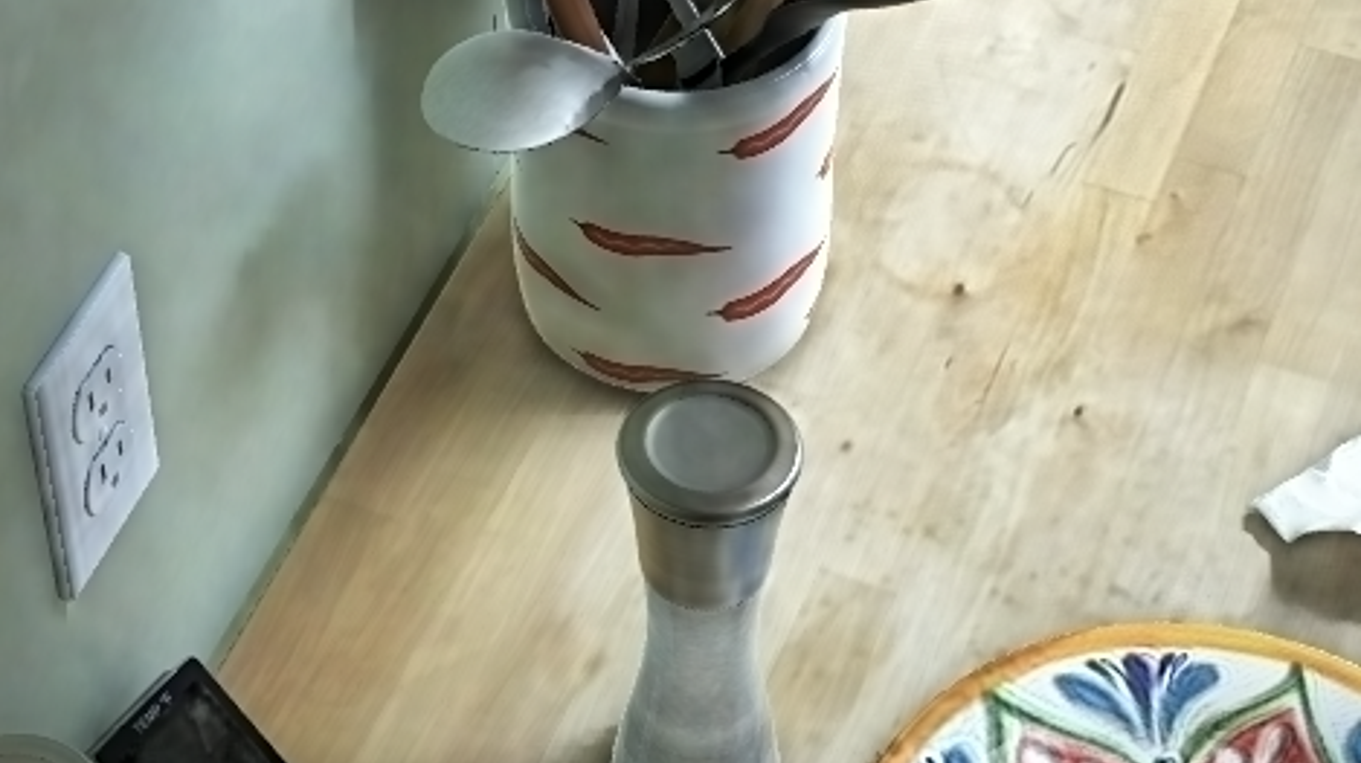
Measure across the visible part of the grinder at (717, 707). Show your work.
True span: about 5.4 cm
Endpoints: (627, 701), (771, 711)
Span in the image = sqrt((771 - 627)^2 + (711 - 701)^2) = 144 px
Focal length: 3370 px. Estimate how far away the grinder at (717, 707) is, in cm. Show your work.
Distance from the camera = focal length * true span / span in the image = 3370 * 5.4 / 144 = 126.4 cm
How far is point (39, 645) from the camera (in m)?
1.18
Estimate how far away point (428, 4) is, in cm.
138.2
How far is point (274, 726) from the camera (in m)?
1.32
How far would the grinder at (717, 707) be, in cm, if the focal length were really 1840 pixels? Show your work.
Distance from the camera = focal length * true span / span in the image = 1840 * 5.4 / 144 = 69.0 cm
